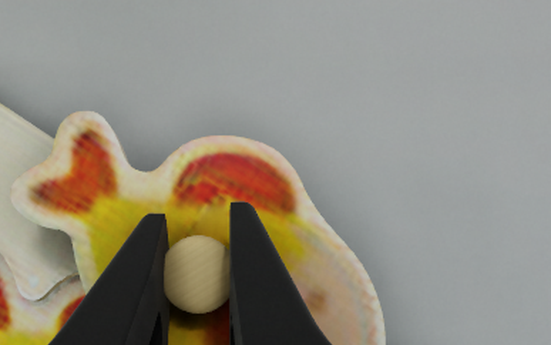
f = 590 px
- I want to know how far pixel (272, 47) is from the camera.
Options: 15 centimetres | 28 centimetres
- 15 centimetres
- depth of pixel (141, 245)
Options: 16 centimetres | 2 centimetres | 8 centimetres | 4 centimetres
- 8 centimetres
- Report the depth value at pixel (205, 77).
Options: 7 centimetres | 10 centimetres | 14 centimetres | 20 centimetres
- 14 centimetres
- what is distance between pixel (543, 43) and pixel (182, 94)
Options: 56 centimetres | 31 centimetres | 17 centimetres | 10 centimetres
- 10 centimetres
- Need to know the nearer one: pixel (182, 94) or pixel (151, 231).
Options: pixel (182, 94) | pixel (151, 231)
- pixel (151, 231)
